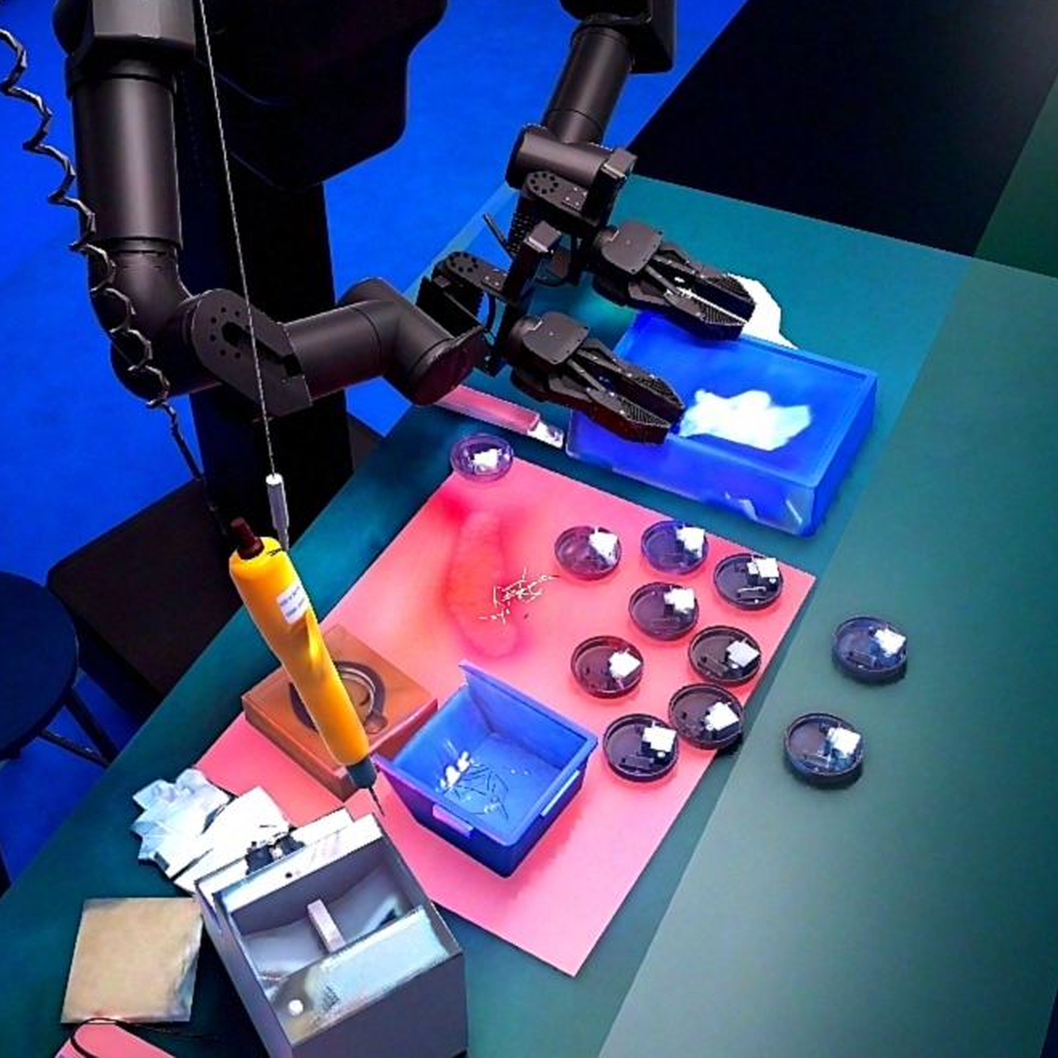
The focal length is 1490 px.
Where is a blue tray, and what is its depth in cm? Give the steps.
Position in the image: (516, 720)
Edges: (430, 830), (535, 700)
Size in the image = √((535 - 430)² + (830 - 700)²) = 167 px
Real size ≈ 13.4 cm
Depth = focal length × real size / size in the image = 1490 × 13.4 / 167 = 119.6 cm
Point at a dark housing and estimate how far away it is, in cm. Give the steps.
Position in the image: (823, 760)
Edges: (795, 719), (850, 774)
Size in the image = √((850 - 795)² + (774 - 719)²) = 78 px
Real size ≈ 6.6 cm
Depth = focal length × real size / size in the image = 1490 × 6.6 / 78 = 126.1 cm
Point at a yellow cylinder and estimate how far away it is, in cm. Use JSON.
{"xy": [319, 682], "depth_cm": 101.6}
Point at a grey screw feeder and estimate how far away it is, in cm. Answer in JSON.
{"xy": [282, 924], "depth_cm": 105.0}
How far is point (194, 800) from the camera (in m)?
1.239
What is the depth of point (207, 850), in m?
1.204
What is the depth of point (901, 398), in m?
1.585
